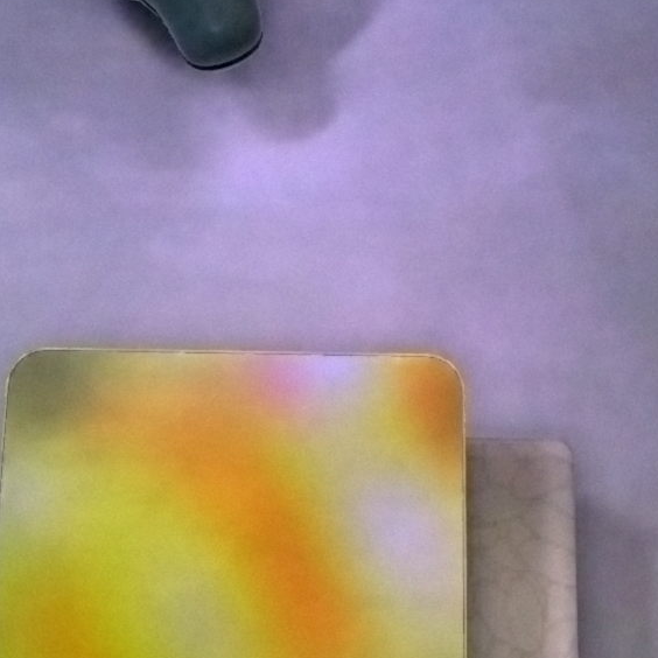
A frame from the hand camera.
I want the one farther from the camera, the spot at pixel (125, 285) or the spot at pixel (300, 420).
That would be the spot at pixel (125, 285).
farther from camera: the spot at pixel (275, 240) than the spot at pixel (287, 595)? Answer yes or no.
Yes.
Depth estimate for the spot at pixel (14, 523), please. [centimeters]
6.9 cm, roughly.
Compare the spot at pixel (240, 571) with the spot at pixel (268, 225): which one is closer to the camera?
The spot at pixel (240, 571) is nearer.
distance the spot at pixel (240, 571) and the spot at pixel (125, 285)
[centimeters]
About 4.6 cm.
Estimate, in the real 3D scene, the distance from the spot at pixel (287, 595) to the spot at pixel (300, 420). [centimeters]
That's roughly 1.0 cm.
